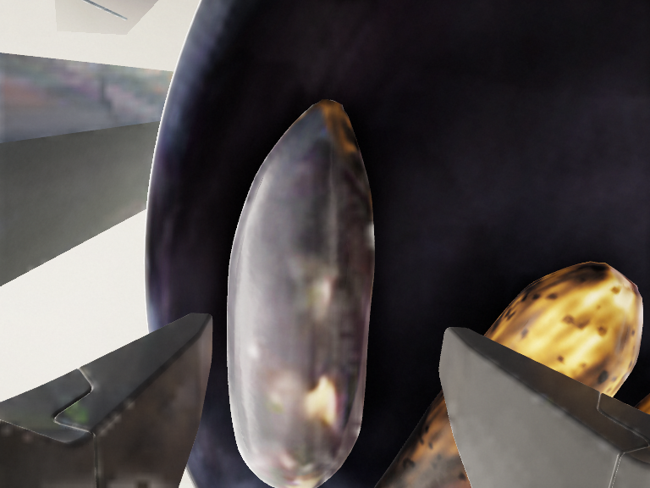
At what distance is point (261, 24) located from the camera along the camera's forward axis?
11.4 centimetres

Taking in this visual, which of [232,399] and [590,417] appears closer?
[590,417]

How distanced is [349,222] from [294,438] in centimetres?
5.0

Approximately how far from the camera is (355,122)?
0.129 metres

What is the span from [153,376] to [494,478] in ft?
0.176

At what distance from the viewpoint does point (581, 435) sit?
6.6 cm

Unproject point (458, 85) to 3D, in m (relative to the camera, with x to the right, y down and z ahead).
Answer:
(0.030, -0.036, 0.126)

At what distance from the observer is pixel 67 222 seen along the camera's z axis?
0.519m

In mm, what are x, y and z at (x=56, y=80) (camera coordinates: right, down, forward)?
(-264, -160, 546)

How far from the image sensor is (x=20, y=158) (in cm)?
38.2

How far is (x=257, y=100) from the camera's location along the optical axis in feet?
0.399

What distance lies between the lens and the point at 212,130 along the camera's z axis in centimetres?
11.9

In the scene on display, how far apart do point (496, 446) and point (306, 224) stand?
2.08 inches

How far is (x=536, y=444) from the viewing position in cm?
7.5

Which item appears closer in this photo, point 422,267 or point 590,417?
point 590,417

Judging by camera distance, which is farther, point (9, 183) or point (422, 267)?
point (9, 183)

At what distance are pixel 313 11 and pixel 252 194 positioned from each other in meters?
0.041
